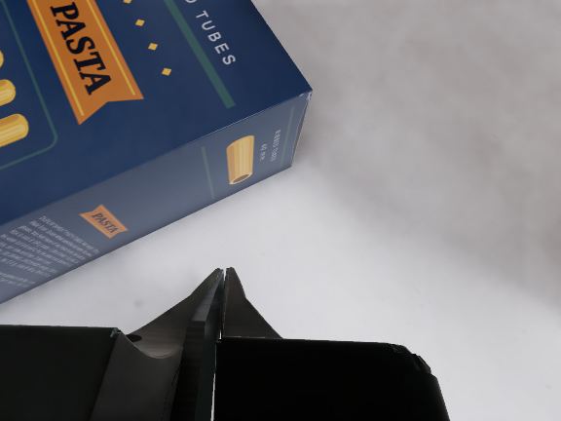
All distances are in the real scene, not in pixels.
point column 330, row 205 / point column 537, row 250 distance: 0.120 meters
point column 84, row 28 / point column 352, row 303 distance: 0.188 meters
point column 175, row 223 / point column 77, row 248 distance: 0.054 meters
closest between point column 2, row 144 and point column 175, row 223: point column 2, row 144
